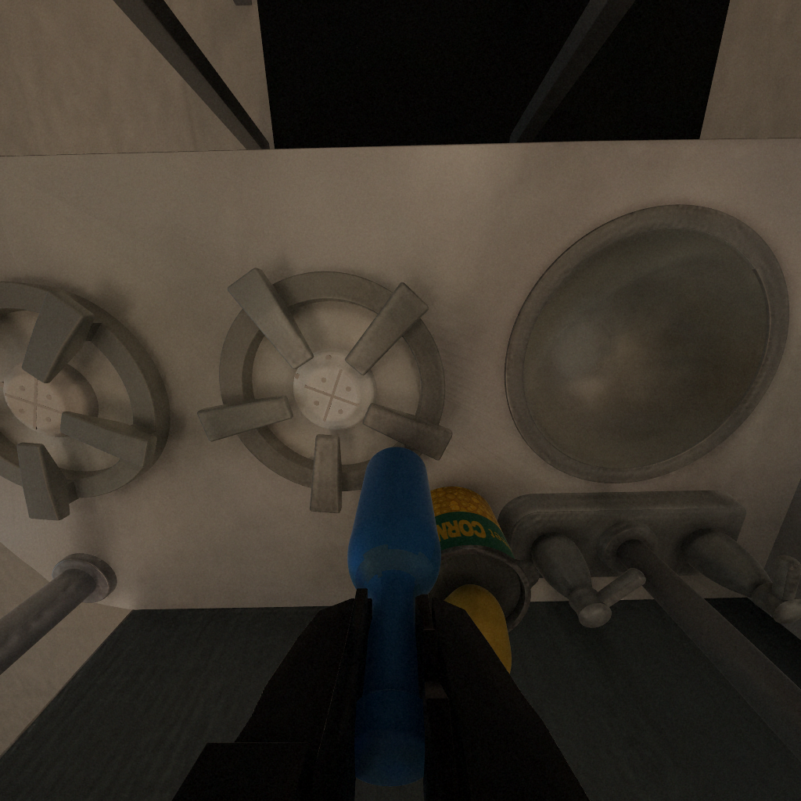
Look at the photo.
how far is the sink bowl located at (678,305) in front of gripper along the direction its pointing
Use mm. 112 millimeters
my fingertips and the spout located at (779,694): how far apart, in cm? 15.6 centimeters
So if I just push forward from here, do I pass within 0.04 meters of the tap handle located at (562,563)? No
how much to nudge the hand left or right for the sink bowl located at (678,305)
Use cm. Right by 19.2 centimeters
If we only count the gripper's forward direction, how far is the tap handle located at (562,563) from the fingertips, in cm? 9.3 centimeters
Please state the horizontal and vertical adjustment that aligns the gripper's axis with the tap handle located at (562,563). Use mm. Right by 96 millimeters; down by 28 millimeters
